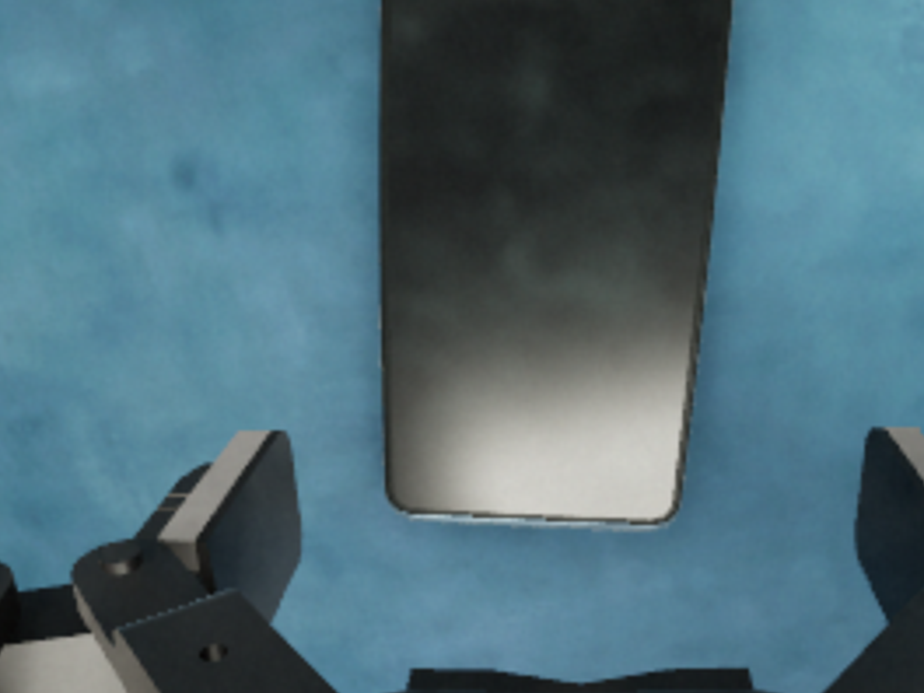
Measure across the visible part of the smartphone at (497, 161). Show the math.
True span ~ 7.1 cm
Endpoints: (378, 155), (716, 174)
Apparent span = sqrt((716 - 378)**2 + (174 - 155)**2) = 339 px
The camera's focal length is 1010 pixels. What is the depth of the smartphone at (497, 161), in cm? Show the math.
Depth = focal length * true span / apparent span = 1010 * 7.1 / 339 = 21.2 cm
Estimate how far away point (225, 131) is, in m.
0.21
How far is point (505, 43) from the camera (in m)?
0.19
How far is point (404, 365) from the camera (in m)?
0.23
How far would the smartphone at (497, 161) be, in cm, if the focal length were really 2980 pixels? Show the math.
Depth = focal length * true span / apparent span = 2980 * 7.1 / 339 = 62.4 cm
